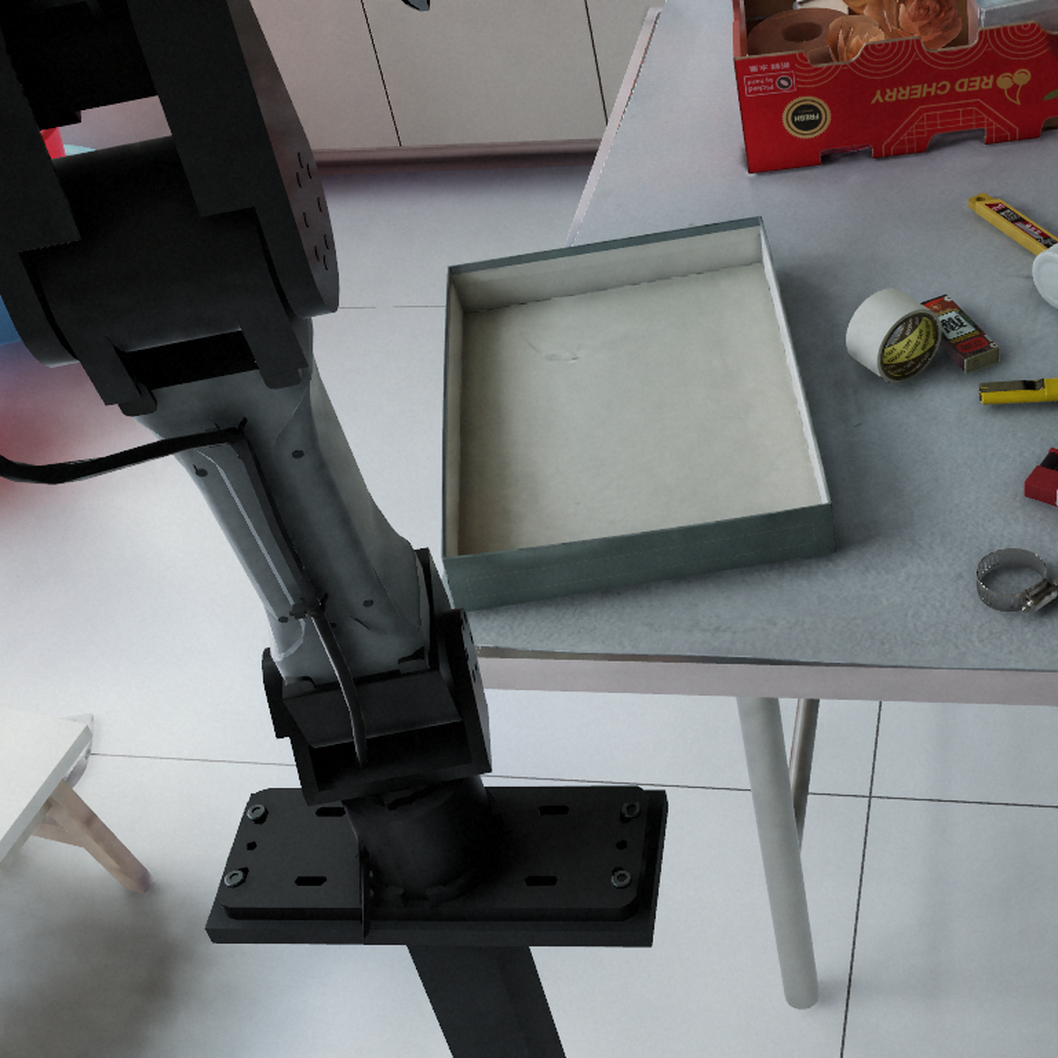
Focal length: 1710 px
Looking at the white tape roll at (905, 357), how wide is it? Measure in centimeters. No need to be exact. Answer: 6 cm
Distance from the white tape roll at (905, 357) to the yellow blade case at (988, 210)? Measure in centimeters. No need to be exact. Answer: About 17 cm.
